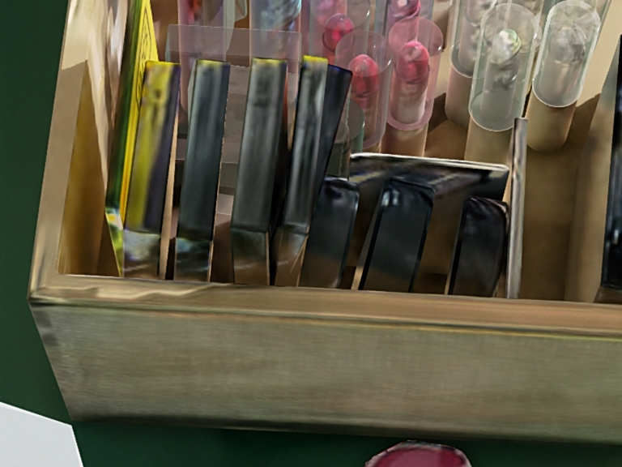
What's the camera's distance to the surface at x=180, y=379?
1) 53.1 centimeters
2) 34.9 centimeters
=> 1
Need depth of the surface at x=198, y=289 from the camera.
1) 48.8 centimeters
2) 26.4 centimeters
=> 1
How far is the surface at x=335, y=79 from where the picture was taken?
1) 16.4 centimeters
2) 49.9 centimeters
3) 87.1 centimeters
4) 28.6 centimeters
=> 2
